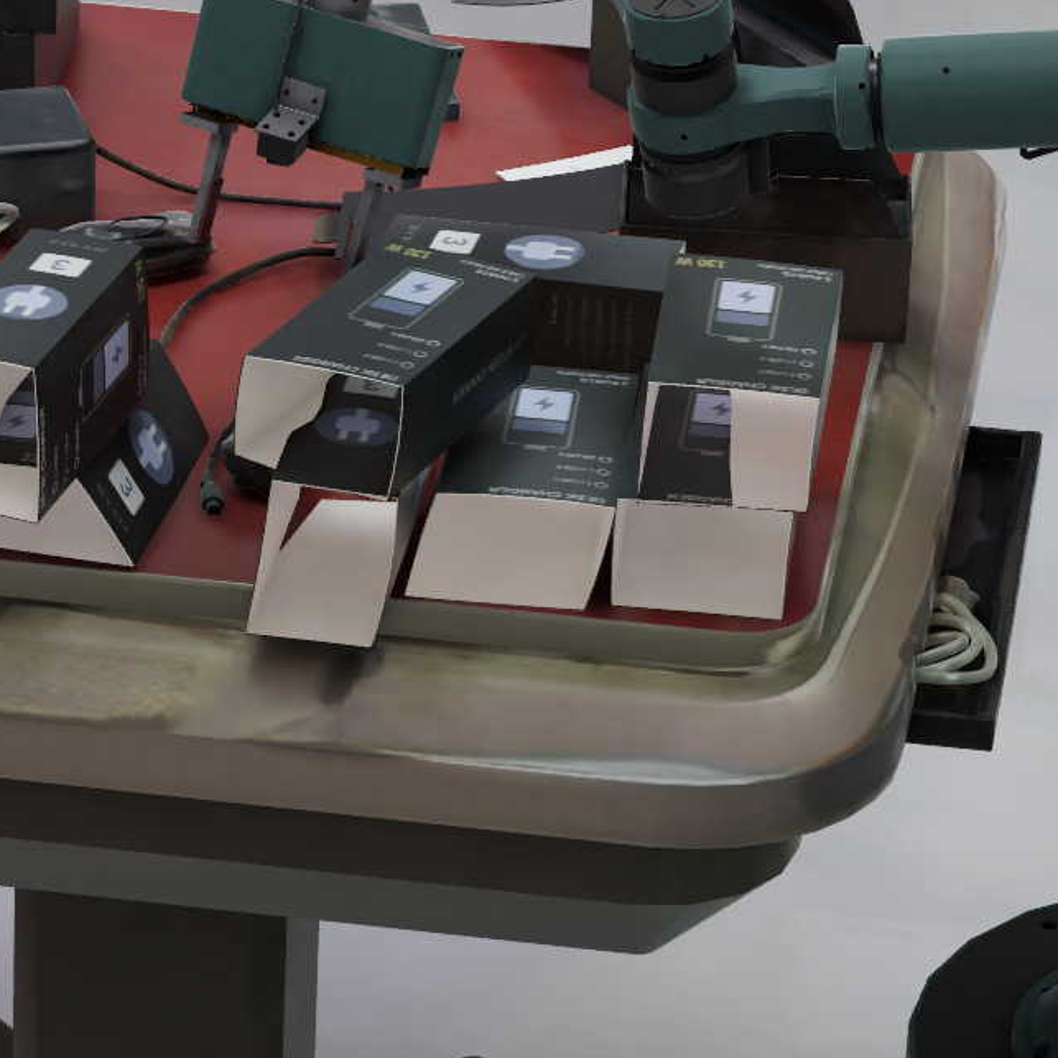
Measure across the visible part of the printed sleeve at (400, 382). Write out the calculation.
Real span ≈ 11.7 cm
Edge pixels: (324, 291), (452, 444)
Span in pixels = √((452 - 324)² + (444 - 291)²) = 199 px
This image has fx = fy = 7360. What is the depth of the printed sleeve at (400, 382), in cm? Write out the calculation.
Depth = focal length × real span / span in pixels = 7360 × 11.7 / 199 = 432.7 cm
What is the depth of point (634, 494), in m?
4.249
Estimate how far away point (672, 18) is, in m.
4.091
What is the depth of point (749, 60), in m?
4.913
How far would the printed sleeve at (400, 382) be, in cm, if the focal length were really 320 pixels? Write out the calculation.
Depth = focal length × real span / span in pixels = 320 × 11.7 / 199 = 18.8 cm
